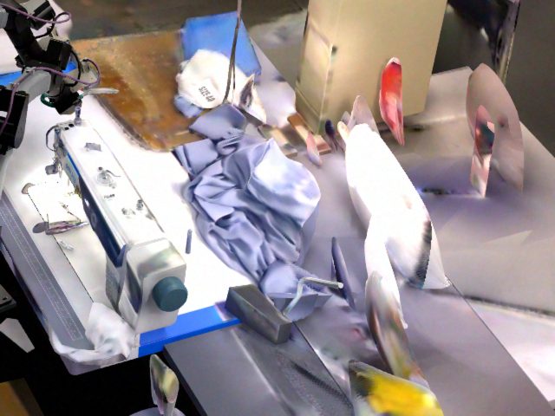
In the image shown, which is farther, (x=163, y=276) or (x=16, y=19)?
(x=16, y=19)

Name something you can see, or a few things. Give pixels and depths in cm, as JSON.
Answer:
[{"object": "white sewing machine", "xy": [116, 237], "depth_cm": 393.5}, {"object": "dark grey block", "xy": [258, 321], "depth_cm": 401.4}]

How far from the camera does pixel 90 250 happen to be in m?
4.19

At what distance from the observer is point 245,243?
166.70 inches

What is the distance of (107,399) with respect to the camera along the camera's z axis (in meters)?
4.75

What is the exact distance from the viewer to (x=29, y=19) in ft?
14.11

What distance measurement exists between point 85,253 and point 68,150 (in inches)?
9.92

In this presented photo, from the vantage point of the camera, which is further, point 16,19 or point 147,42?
point 147,42

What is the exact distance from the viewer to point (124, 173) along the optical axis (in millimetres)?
4085

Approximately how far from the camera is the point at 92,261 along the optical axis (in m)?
4.16

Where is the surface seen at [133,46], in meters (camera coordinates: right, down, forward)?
(-0.400, -0.448, 4.841)

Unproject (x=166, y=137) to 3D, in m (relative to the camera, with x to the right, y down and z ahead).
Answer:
(-0.287, -0.184, 4.541)

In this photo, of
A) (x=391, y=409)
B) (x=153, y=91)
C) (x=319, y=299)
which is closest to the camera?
(x=391, y=409)

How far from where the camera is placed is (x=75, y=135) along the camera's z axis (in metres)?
4.17

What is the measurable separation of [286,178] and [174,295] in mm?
544

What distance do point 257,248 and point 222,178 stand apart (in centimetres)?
27.9

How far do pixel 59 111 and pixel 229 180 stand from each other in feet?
1.51

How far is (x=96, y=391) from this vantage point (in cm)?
476.9
